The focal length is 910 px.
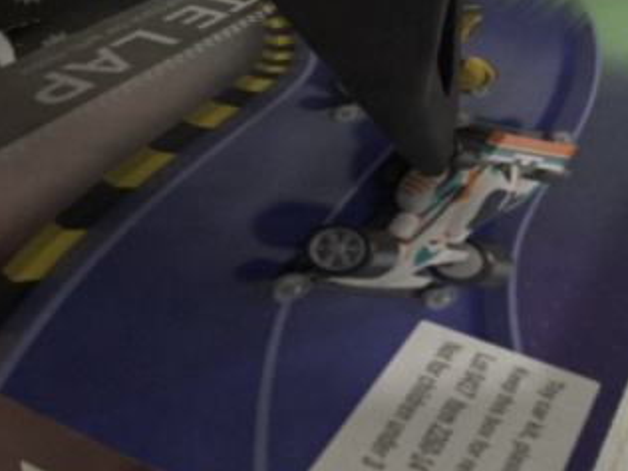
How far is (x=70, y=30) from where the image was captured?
0.46 metres

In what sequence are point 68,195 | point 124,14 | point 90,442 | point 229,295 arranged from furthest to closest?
point 124,14
point 68,195
point 229,295
point 90,442

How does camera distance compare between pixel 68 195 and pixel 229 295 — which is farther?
pixel 68 195

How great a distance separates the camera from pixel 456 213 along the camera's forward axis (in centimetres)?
14.8

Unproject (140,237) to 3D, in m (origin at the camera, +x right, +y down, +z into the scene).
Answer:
(-0.027, 0.000, 0.140)

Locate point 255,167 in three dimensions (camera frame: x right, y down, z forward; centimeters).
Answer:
(-1.0, -1.2, 15.9)

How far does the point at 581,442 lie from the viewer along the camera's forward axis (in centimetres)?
10.7

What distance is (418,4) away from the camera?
89 millimetres

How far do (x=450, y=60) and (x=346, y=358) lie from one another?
54mm

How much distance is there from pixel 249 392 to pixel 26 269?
42mm

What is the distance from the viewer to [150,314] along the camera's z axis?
0.12m

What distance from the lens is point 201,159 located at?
0.16 meters

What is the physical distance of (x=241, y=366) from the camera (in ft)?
0.38

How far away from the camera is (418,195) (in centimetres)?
15.3

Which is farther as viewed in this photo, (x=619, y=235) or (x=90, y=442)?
(x=619, y=235)

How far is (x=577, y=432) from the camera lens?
0.11 meters

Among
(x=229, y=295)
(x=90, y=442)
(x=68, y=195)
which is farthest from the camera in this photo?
(x=68, y=195)

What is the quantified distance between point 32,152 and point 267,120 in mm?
43

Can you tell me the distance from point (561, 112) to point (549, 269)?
0.06 m

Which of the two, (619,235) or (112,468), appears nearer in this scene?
(112,468)

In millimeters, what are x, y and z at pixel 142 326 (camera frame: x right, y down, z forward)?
(-23, 12, 123)

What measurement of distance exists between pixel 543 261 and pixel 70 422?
0.238 ft
